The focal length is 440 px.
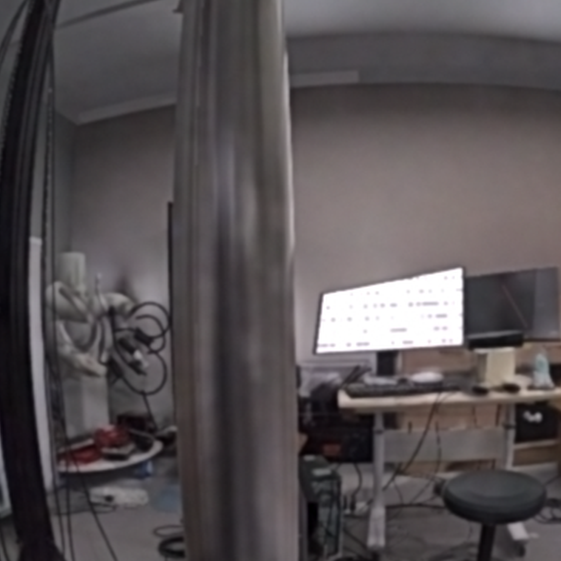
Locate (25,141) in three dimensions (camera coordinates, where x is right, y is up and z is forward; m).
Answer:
(-0.711, 0.407, 1.069)

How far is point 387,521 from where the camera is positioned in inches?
68.16

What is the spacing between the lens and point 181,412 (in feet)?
0.199

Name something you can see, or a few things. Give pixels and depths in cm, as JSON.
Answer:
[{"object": "black stool", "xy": [477, 487], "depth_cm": 102.1}]

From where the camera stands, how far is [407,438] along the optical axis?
5.716ft

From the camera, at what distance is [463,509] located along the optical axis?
0.950 m

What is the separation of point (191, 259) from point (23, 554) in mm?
1247

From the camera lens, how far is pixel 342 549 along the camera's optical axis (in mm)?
1513

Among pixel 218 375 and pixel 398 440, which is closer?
pixel 218 375

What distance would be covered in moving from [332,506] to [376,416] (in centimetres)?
45.7

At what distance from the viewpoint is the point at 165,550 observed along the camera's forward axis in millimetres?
1455

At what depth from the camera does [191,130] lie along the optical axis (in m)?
0.063

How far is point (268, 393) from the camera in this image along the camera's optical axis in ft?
0.194

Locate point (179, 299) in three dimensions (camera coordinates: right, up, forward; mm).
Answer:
(-14, -3, 62)

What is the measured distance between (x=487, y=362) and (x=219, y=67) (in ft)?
5.651

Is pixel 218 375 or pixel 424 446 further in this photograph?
pixel 424 446
